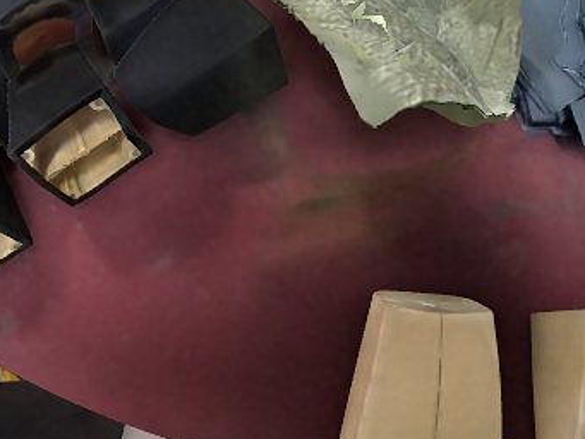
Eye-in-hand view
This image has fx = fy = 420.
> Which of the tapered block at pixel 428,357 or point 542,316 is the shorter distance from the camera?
The tapered block at pixel 428,357.
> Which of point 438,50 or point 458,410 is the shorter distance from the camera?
Point 458,410.
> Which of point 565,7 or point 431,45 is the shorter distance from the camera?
Point 431,45.
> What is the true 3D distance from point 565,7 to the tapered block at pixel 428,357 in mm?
238mm.
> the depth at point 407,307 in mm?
151mm.
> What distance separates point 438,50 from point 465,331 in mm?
116mm.
